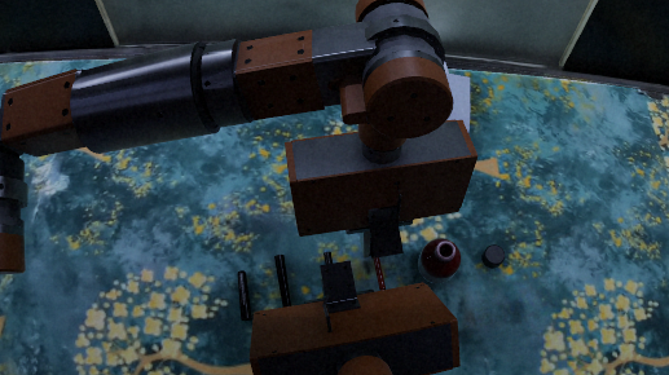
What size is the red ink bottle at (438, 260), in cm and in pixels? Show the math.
True size ≈ 4.5 cm
Edges: (424, 246), (453, 275)
Apparent size = √((453 − 424)² + (275 − 246)²) = 41 px
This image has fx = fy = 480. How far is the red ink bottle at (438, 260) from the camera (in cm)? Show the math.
Distance = focal length × true size / apparent size = 480 × 4.5 / 41 = 52.7 cm
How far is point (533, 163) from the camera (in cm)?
62.3
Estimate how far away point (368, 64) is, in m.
0.255
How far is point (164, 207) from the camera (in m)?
0.564
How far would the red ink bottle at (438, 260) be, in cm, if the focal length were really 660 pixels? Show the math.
Distance = focal length × true size / apparent size = 660 × 4.5 / 41 = 72.4 cm
